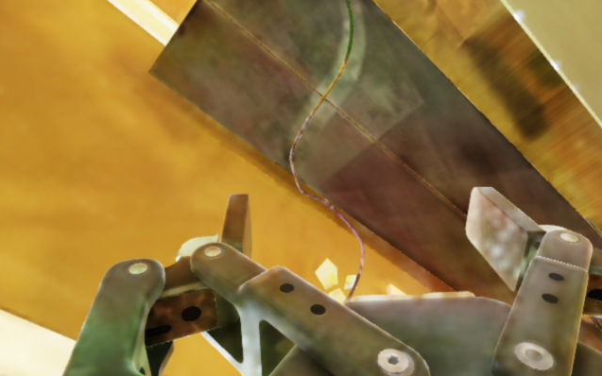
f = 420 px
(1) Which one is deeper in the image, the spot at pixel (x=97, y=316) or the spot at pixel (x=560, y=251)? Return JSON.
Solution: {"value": "spot at pixel (x=560, y=251)"}
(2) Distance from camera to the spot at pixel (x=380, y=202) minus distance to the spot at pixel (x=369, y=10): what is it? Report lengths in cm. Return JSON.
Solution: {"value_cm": 24.1}
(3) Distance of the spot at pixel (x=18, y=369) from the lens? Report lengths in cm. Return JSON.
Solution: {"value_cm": 40.8}
